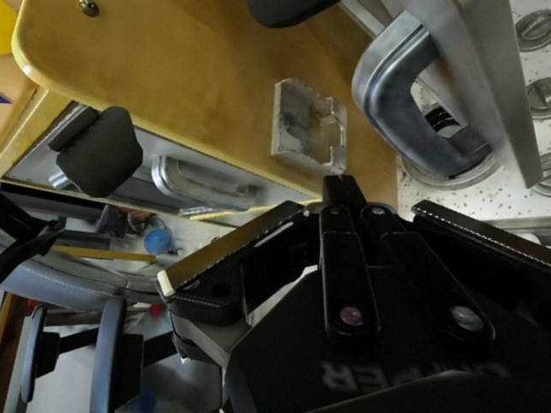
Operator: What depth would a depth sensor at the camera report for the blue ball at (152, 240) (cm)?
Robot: About 182.3 centimetres from the camera.
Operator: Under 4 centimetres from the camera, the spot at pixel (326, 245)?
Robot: No.
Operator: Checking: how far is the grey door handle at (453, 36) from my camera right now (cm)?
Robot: Estimated at 8.2 centimetres.
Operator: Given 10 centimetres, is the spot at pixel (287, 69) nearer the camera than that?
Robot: No.
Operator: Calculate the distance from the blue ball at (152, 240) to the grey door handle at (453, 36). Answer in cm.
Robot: I'd say 191.9 centimetres.
